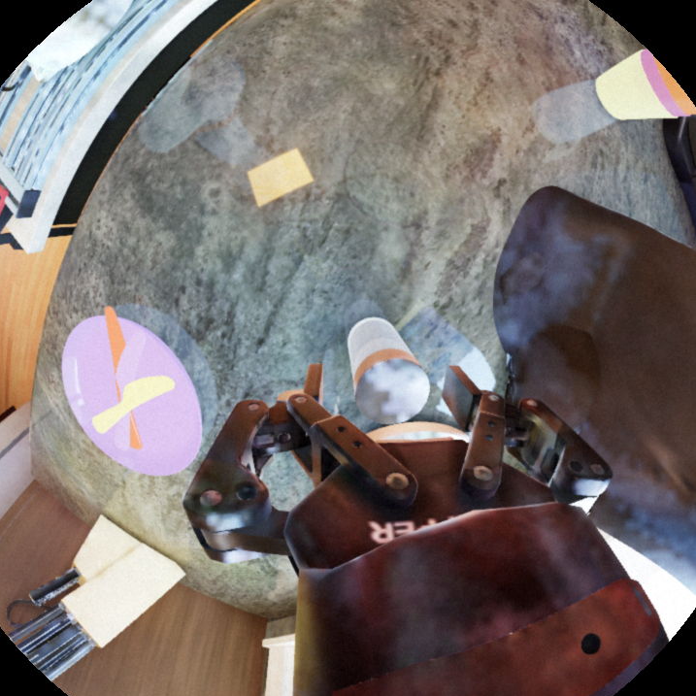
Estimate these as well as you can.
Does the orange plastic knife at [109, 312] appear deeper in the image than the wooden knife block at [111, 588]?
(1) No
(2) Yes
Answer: (1) No
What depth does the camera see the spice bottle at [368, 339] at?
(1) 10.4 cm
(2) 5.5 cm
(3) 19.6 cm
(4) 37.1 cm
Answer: (3) 19.6 cm
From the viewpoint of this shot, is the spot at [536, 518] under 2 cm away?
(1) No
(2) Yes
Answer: (1) No
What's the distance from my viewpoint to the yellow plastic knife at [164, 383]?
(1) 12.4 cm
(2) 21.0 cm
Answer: (2) 21.0 cm
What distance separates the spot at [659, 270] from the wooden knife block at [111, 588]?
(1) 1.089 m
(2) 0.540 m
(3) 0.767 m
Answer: (3) 0.767 m
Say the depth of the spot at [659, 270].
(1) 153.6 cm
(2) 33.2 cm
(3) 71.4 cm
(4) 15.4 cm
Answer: (4) 15.4 cm
